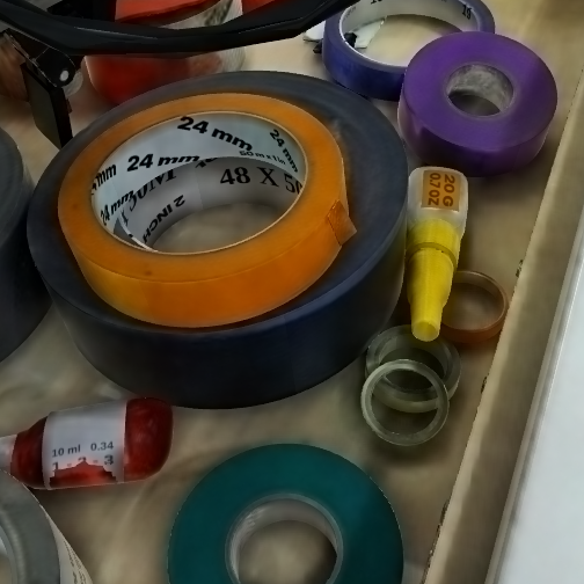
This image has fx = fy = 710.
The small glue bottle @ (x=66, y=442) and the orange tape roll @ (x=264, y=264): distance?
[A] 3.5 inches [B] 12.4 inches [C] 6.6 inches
[A] 3.5 inches
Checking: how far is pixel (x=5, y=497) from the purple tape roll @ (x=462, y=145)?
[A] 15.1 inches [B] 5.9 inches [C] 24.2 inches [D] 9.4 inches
[D] 9.4 inches
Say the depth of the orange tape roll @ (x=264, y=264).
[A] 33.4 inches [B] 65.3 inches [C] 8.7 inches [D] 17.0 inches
[C] 8.7 inches
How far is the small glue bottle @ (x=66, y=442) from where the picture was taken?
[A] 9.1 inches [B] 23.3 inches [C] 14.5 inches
[A] 9.1 inches
